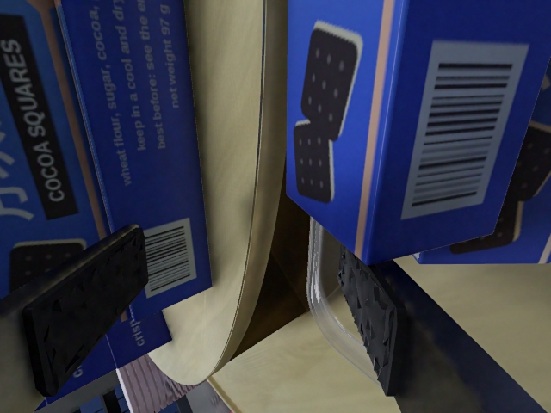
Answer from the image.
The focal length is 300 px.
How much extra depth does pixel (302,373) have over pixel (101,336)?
33.7cm.

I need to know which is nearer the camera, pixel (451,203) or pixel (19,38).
Pixel (451,203).

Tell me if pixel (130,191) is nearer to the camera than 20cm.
Yes.

